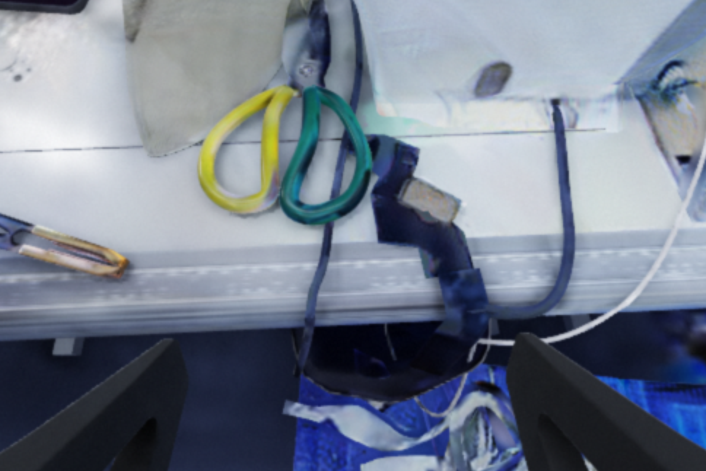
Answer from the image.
How far away is pixel (324, 341) from the hand's fingertips? Measure in millimeters. Answer in JSON. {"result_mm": 338}
closest to fingertips? the dark angular strip at (417, 220) / pixel (407, 12)
Answer in JSON. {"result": "dark angular strip at (417, 220)"}
Estimate how far the orange snips at (19, 225) sits to the left or right of the gripper tips. Measure in millimeters. Answer in JSON. Use signs: + is right. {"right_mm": -213}
How far should the end effector advance along its axis to be level with the orange snips at (19, 225)? Measure in millimeters. Answer in JSON. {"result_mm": 162}
What is the depth gap between the gripper fingertips and the dark blue cable at (568, 260), along the approach direction only? Measure in millimeters. Answer in JSON. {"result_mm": 144}
